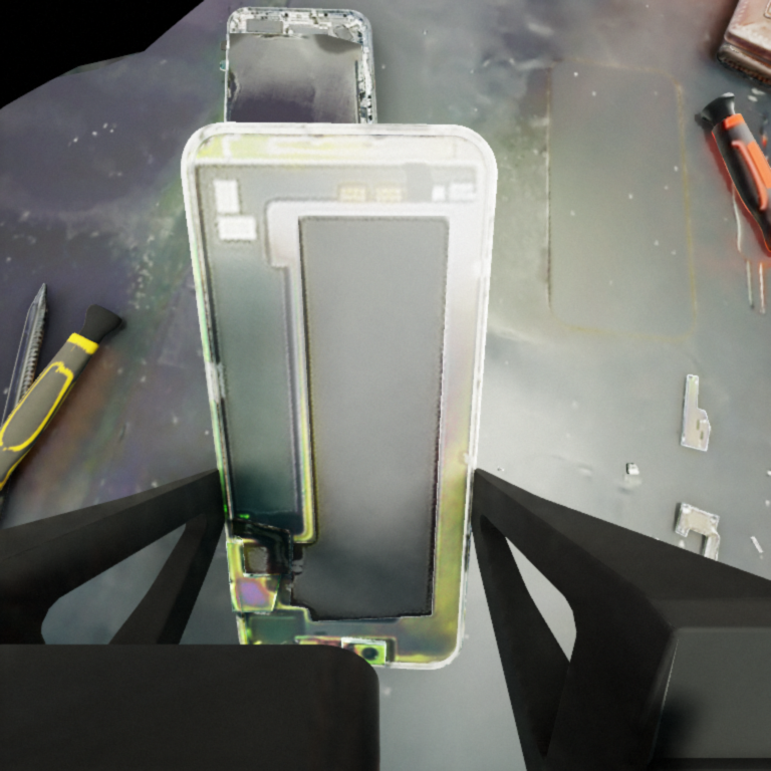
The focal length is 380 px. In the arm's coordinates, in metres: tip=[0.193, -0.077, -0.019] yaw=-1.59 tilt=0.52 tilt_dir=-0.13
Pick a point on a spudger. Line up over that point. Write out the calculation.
Spudger: at (25, 350)
Spot straight below the gripper: (352, 473)
Gap right in the image ~ -0.149 m
Gap up in the image ~ 0.056 m
Image right, in the arm's axes = (cos(yaw), sin(yaw)) = (cos(-1.59), sin(-1.59)) = (-0.019, -1.000)
Image up, in the arm's axes = (-sin(yaw), cos(yaw)) = (1.000, -0.019)
Move = gap right * image right + gap up * image up = -0.149 * (-0.019, -1.000) + 0.056 * (1.000, -0.019) = (0.059, 0.148) m
Goal = tip + move = (0.193, -0.077) + (0.059, 0.148) = (0.252, 0.071) m
Distance to move = sqrt(0.059**2 + 0.148**2) = 0.159 m
Lined up to begin with (within 0.02 m)? 0.159 >= 0.02, so no
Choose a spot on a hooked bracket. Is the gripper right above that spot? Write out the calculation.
Hooked bracket: at (690, 512)
Spot straight below the gripper: (352, 473)
Gap right in the image ~ 0.161 m
Gap up in the image ~ -0.019 m
Image right, in the arm's axes = (cos(yaw), sin(yaw)) = (cos(-1.59), sin(-1.59)) = (-0.019, -1.000)
Image up, in the arm's axes = (-sin(yaw), cos(yaw)) = (1.000, -0.019)
Move = gap right * image right + gap up * image up = 0.161 * (-0.019, -1.000) + (-0.019) * (1.000, -0.019) = (-0.022, -0.161) m
Goal = tip + move = (0.193, -0.077) + (-0.022, -0.161) = (0.171, -0.238) m
Distance to move = sqrt((-0.022)**2 + (-0.161)**2) = 0.162 m
Lined up (within 0.02 m)? 0.162 >= 0.02, so no
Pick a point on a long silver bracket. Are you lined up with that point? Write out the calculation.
Long silver bracket: at (699, 440)
Spot straight below the gripper: (352, 473)
Gap right in the image ~ 0.173 m
Gap up in the image ~ 0.015 m
Image right, in the arm's axes = (cos(yaw), sin(yaw)) = (cos(-1.59), sin(-1.59)) = (-0.019, -1.000)
Image up, in the arm's axes = (-sin(yaw), cos(yaw)) = (1.000, -0.019)
Move = gap right * image right + gap up * image up = 0.173 * (-0.019, -1.000) + 0.015 * (1.000, -0.019) = (0.012, -0.173) m
Goal = tip + move = (0.193, -0.077) + (0.012, -0.173) = (0.205, -0.250) m
Distance to move = sqrt(0.012**2 + (-0.173)**2) = 0.173 m
Lined up (within 0.02 m)? 0.173 >= 0.02, so no
